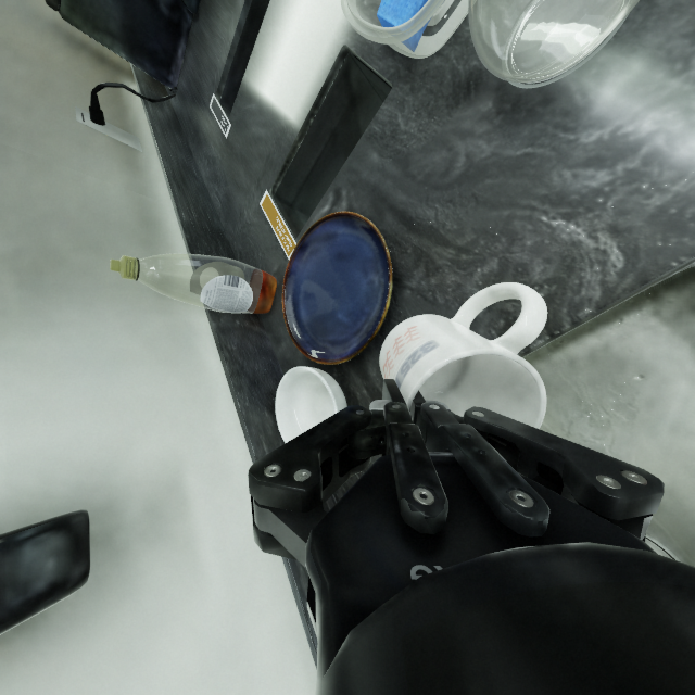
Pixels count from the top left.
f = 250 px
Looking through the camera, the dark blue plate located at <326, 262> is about 39 centimetres away.
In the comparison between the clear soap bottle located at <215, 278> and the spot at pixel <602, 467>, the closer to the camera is the spot at pixel <602, 467>.
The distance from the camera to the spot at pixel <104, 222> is 44 centimetres.
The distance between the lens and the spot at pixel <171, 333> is 39 centimetres.
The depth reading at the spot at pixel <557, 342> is 32 centimetres.
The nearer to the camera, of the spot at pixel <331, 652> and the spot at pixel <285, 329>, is the spot at pixel <331, 652>.
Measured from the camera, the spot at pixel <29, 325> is 29 centimetres away.
